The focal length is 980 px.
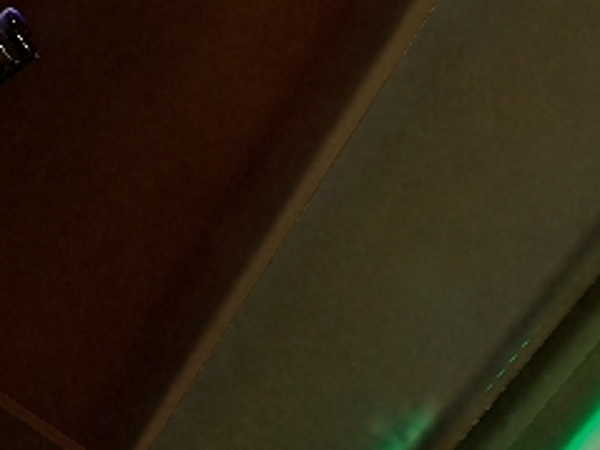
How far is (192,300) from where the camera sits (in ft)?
1.43

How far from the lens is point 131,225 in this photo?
42.7cm

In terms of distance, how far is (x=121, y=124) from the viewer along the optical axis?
41.3 centimetres

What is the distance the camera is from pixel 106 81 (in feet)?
1.34

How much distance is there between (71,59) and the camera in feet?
1.33

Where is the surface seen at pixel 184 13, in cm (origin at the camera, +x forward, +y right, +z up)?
(39.5, -4.6, 8.6)

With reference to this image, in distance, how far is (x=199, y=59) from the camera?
1.313 ft

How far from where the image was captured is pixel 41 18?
402mm

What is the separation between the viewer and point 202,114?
0.41 m

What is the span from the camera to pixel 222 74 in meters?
0.40
